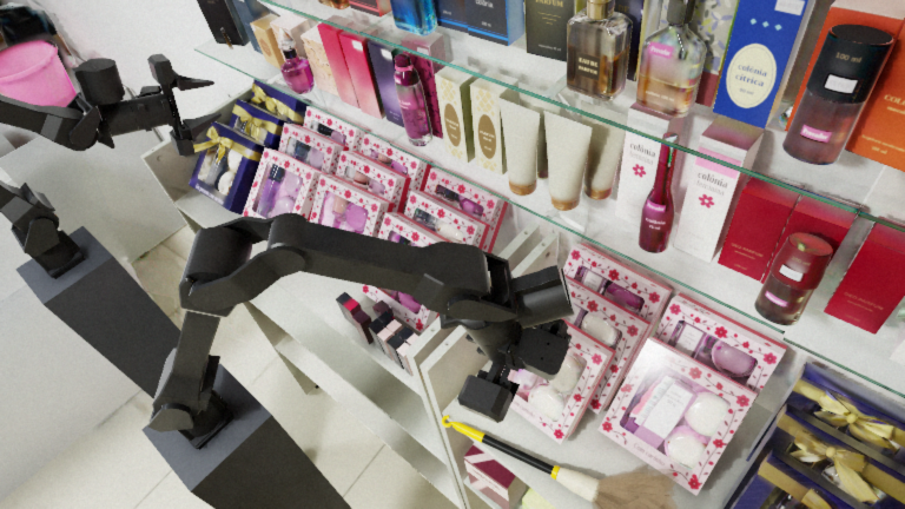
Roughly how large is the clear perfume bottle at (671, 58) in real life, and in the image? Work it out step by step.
Real size ≈ 9.6 cm
Edge pixels: (660, 112), (679, 24)
Size in pixels = sqrt((679 - 660)^2 + (112 - 24)^2) = 90 px
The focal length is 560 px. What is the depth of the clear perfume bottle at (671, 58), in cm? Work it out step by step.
Depth = focal length * real size / size in pixels = 560 * 9.6 / 90 = 59.7 cm
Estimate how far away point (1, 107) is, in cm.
88.0
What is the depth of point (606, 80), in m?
0.63
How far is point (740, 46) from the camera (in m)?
0.54
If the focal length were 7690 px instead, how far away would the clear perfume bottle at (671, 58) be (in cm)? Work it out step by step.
Depth = focal length * real size / size in pixels = 7690 * 9.6 / 90 = 820.3 cm
